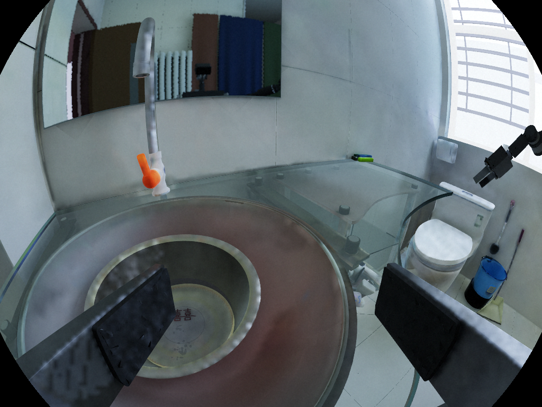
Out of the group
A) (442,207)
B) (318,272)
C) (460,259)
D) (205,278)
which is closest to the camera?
(318,272)

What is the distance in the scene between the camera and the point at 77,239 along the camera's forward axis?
0.751 ft

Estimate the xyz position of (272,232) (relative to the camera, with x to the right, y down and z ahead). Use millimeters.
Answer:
(2, 46, 324)

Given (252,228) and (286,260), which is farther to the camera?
(252,228)

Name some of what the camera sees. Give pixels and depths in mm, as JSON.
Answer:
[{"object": "dustpan", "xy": [478, 312], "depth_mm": 738}, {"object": "white cistern lid", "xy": [466, 193], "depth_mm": 908}, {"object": "blue trash bin", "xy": [489, 268], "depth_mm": 825}, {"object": "tap", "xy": [146, 35], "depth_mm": 152}]

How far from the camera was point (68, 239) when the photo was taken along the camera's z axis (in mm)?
217

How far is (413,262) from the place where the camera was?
0.818 metres

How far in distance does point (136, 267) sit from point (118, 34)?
470 mm

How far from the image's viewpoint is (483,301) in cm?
73.0

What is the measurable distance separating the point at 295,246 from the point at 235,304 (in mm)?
120

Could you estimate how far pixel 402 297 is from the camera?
0.057 metres

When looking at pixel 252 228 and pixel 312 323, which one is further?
pixel 252 228

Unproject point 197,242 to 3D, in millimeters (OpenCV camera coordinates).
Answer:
(-114, 60, 301)

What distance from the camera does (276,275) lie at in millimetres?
285

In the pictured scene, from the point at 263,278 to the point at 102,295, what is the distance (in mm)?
235

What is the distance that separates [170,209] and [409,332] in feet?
1.291

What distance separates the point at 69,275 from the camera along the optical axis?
0.190 metres

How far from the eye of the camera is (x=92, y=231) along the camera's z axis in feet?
0.851
